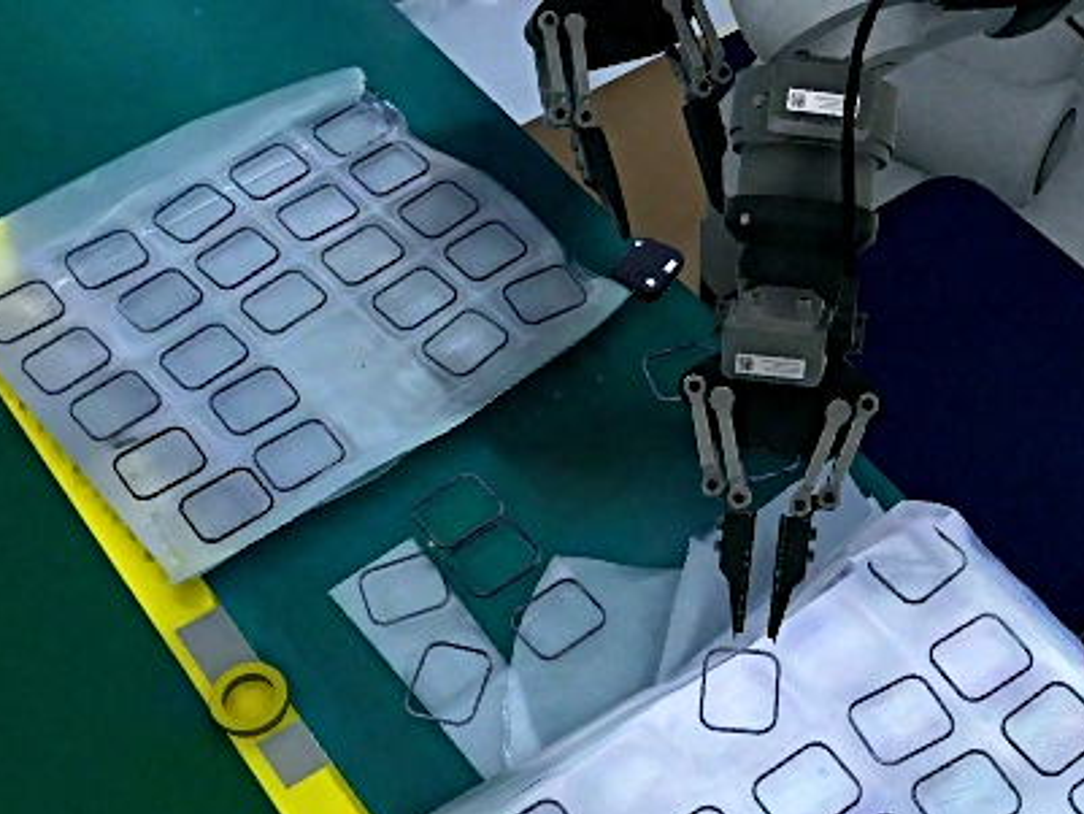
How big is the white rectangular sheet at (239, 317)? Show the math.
True span ~ 30.1 cm
Edges: (45, 429), (488, 175)
Span in pixels = sqrt((488 - 45)**2 + (429 - 175)**2) = 511 px
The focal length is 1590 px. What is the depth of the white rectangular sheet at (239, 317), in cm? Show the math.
Distance from the camera = focal length * true span / span in pixels = 1590 * 30.1 / 511 = 93.7 cm
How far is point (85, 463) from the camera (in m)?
0.86
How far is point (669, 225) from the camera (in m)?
1.37
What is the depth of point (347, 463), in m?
0.85
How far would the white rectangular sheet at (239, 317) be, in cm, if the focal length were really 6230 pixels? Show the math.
Distance from the camera = focal length * true span / span in pixels = 6230 * 30.1 / 511 = 367.0 cm
